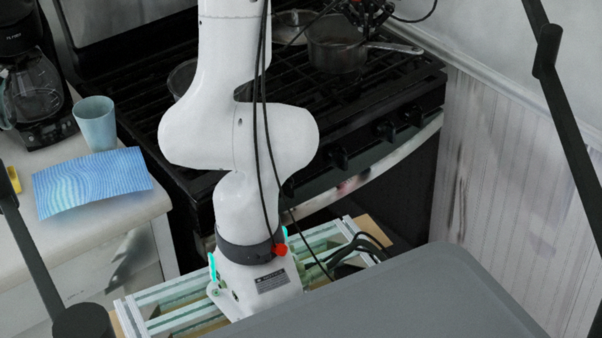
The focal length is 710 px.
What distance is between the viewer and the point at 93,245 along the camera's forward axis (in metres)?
1.45

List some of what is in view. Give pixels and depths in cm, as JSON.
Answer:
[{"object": "teal cup", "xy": [103, 125], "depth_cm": 153.4}, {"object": "black stovetop", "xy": [377, 96], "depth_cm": 170.3}, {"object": "blue fabric", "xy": [131, 173], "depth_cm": 151.5}, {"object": "small silver pot", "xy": [330, 41], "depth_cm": 179.3}]

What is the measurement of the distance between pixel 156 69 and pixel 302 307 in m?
1.03

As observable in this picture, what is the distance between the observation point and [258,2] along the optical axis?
1037mm

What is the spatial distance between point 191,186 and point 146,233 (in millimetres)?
161

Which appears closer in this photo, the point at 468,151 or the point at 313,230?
the point at 313,230

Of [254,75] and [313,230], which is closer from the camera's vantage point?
[254,75]

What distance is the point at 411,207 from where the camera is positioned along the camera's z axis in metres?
2.06

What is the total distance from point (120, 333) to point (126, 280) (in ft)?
0.89

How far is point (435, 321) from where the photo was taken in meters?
1.06

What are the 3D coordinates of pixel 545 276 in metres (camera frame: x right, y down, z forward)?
(0.667, 0.293, 1.948)

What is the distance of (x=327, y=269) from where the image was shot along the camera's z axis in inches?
51.84

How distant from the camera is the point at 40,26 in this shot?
158.7cm

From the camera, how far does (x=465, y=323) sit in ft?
3.47

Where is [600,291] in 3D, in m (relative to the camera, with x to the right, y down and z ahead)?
(0.755, 0.309, 1.798)

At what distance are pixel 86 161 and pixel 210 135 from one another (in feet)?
1.85

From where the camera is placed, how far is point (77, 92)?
1821mm

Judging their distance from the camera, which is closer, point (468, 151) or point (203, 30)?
point (203, 30)
